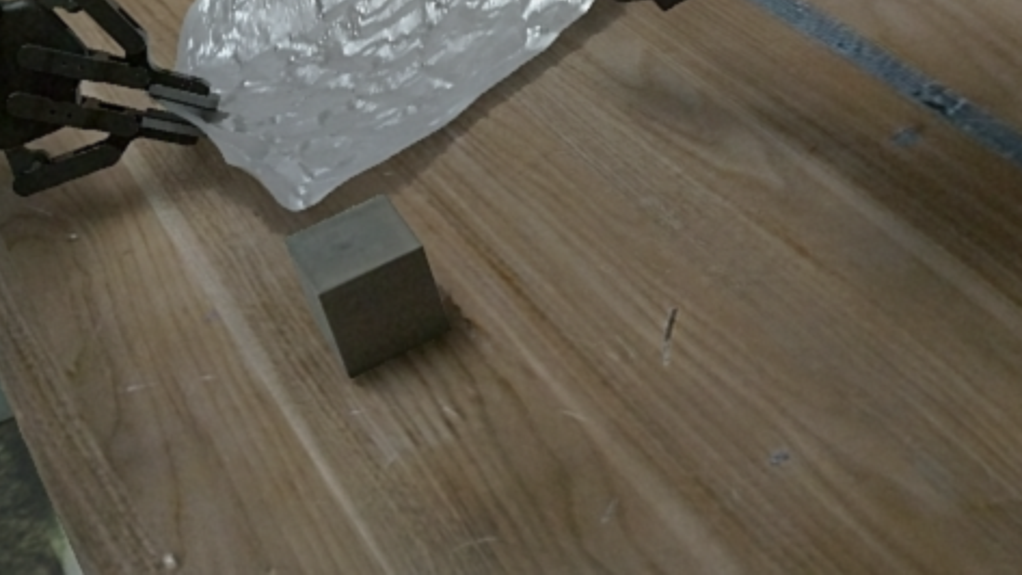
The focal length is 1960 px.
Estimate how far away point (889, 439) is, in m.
0.814
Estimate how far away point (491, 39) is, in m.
1.126
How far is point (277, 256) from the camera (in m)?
1.014
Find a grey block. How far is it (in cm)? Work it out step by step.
Pixel: (370, 247)
Endpoints: (337, 214), (401, 354)
Size in pixels = √((401 − 337)² + (354 − 214)²) = 154 px
Physical size ≈ 7.3 cm
Distance from the camera = focal length × physical size ÷ size in pixels = 1960 × 7.3 ÷ 154 = 92.9 cm
